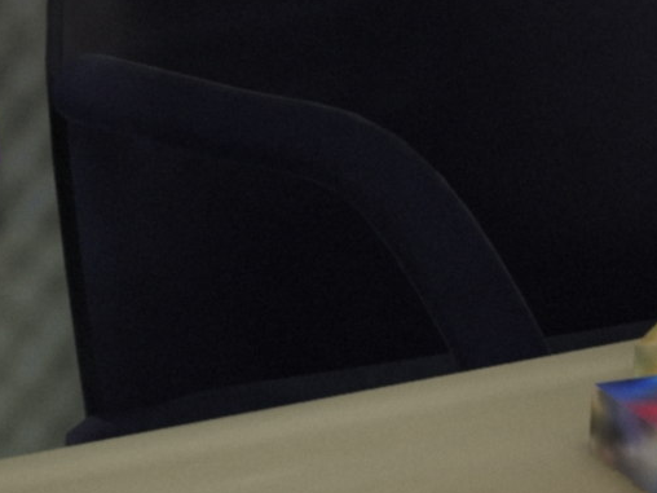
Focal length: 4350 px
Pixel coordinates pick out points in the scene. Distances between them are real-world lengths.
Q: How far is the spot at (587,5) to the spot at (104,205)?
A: 33 cm
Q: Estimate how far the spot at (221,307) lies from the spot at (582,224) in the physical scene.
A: 24 cm
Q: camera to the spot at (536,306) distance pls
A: 258 cm
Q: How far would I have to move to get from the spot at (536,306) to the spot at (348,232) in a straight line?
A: 14 cm
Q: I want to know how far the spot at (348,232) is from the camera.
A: 251 cm
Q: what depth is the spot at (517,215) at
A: 256 cm
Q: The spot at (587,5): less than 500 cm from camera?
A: yes
